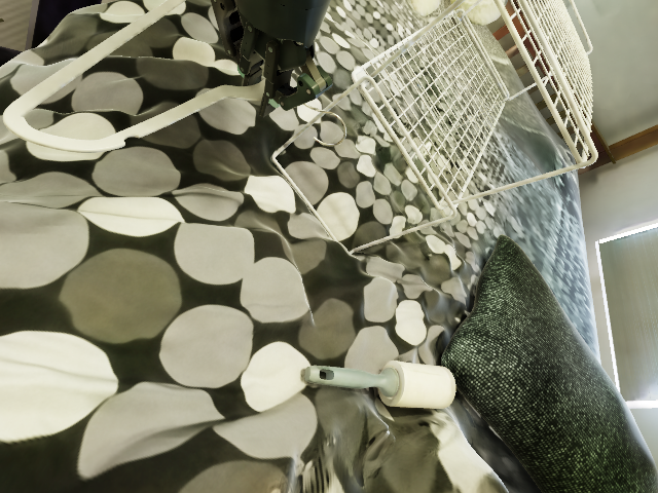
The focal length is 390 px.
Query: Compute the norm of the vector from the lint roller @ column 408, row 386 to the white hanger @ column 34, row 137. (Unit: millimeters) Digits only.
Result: 473
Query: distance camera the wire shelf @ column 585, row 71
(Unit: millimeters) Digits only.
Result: 642
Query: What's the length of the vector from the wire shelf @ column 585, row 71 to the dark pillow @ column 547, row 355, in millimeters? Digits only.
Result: 511
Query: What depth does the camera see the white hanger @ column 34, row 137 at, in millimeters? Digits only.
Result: 282
